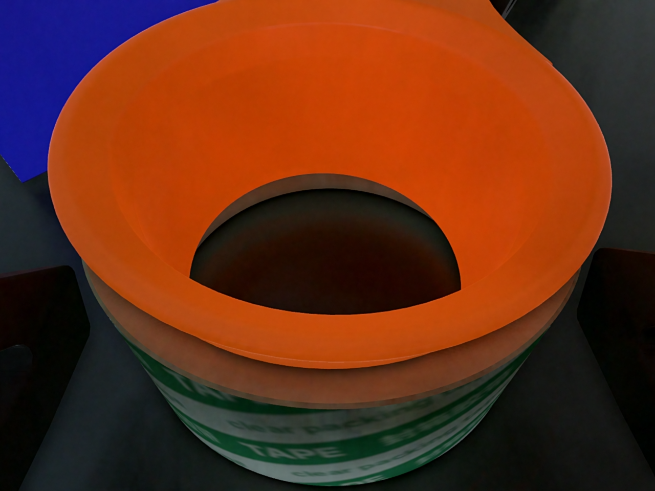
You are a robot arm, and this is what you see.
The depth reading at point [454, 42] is 0.084m.
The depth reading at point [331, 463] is 0.067m.
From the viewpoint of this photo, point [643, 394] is 0.061m away.
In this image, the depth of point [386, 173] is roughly 0.116m.
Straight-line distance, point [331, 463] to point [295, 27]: 0.084m.
